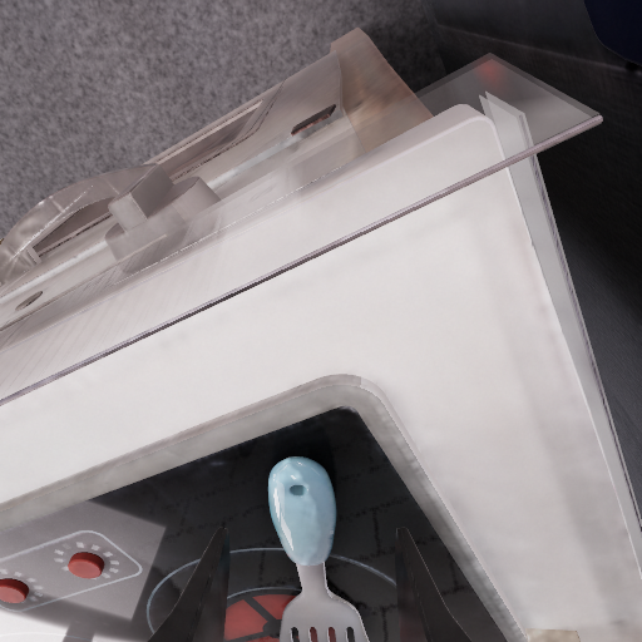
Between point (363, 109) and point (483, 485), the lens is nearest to point (483, 485).
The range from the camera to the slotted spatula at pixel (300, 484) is 0.135 meters.
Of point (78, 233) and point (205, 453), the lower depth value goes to point (205, 453).
